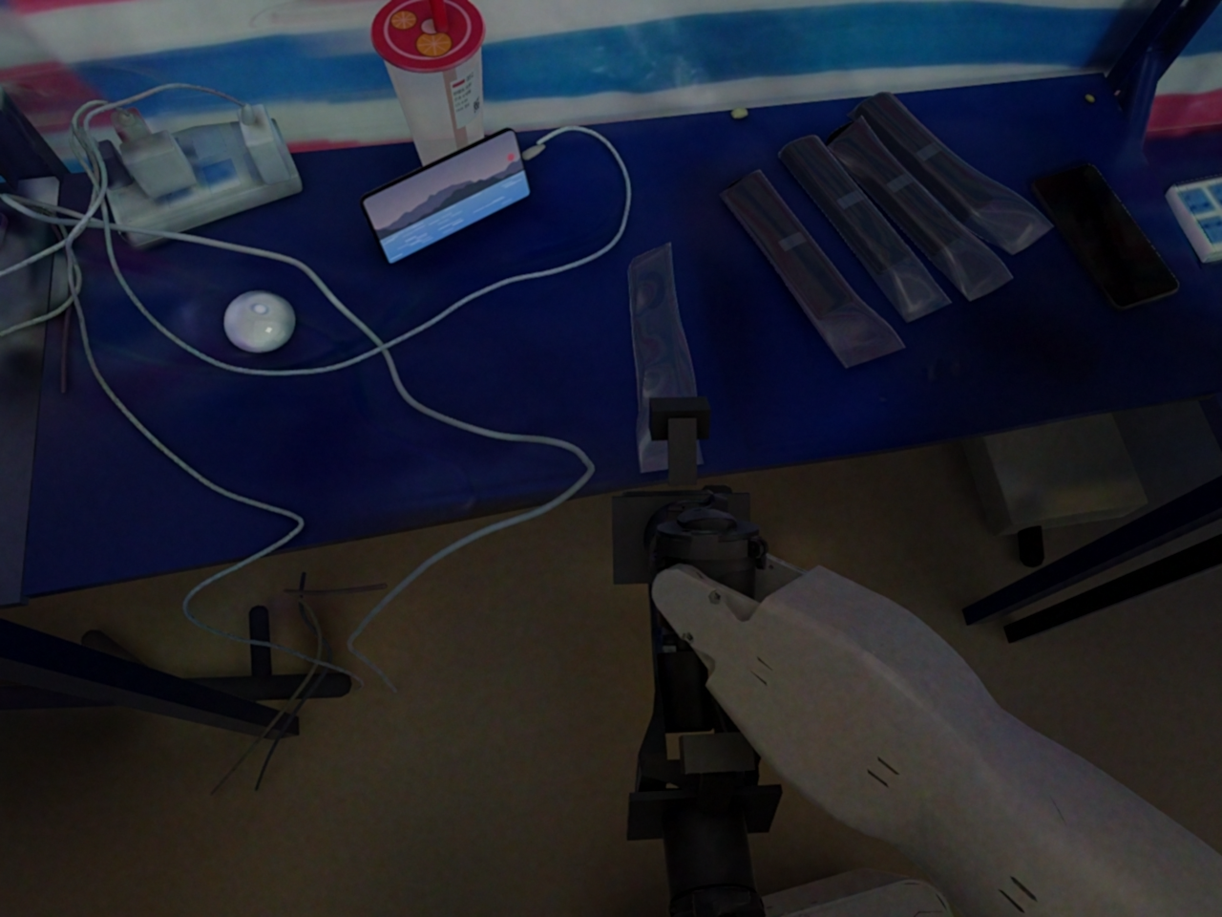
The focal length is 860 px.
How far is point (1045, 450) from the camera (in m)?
1.52
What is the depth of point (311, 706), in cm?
139.0
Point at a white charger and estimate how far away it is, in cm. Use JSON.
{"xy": [263, 137], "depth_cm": 77.2}
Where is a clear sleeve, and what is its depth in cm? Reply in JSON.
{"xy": [769, 220], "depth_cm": 83.5}
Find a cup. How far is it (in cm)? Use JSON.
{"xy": [436, 89], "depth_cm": 71.7}
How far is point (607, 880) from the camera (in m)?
1.31
